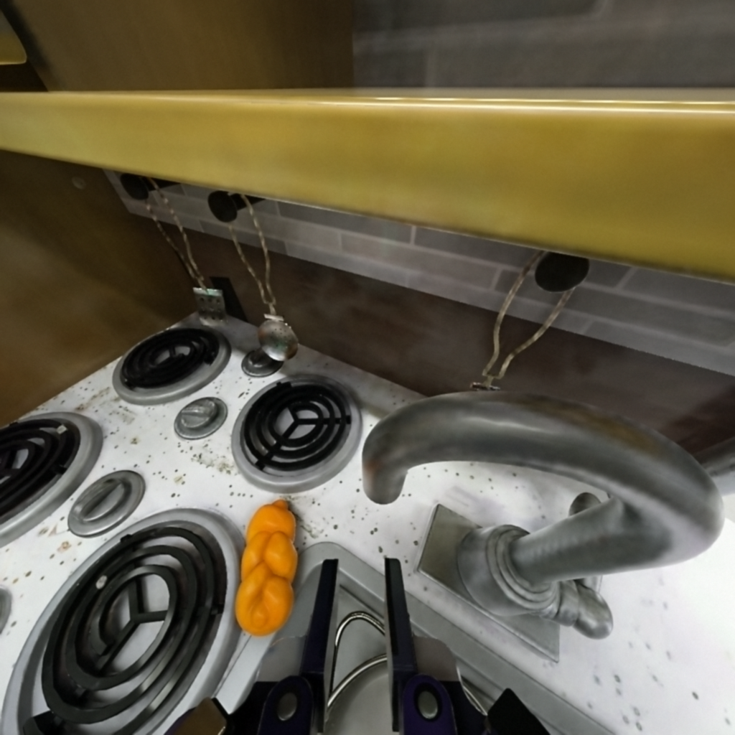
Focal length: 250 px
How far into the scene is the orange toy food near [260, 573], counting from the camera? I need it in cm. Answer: 17.1 centimetres.
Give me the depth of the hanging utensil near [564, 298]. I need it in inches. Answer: 4.7 inches.
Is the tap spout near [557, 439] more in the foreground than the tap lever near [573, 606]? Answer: Yes.
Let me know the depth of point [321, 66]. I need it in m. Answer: 0.104 metres.
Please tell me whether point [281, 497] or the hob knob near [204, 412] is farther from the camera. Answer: The hob knob near [204, 412].
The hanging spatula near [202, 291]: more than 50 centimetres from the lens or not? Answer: No.
